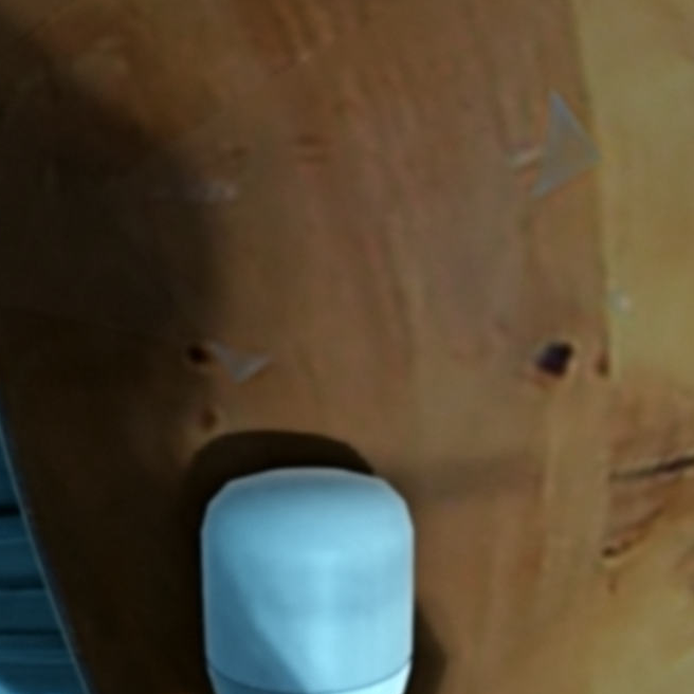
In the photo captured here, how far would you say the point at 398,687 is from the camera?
124 millimetres

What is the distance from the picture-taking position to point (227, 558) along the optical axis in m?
0.12

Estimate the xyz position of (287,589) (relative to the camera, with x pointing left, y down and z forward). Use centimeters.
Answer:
(1.1, 4.6, 11.5)

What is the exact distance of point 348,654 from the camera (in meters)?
0.12

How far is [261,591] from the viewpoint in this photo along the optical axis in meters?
0.12

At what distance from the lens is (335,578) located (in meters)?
0.12

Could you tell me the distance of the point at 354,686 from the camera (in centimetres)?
11.5

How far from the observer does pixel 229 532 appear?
121 mm

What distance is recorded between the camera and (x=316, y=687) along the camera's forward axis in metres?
0.11

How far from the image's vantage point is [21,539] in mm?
163
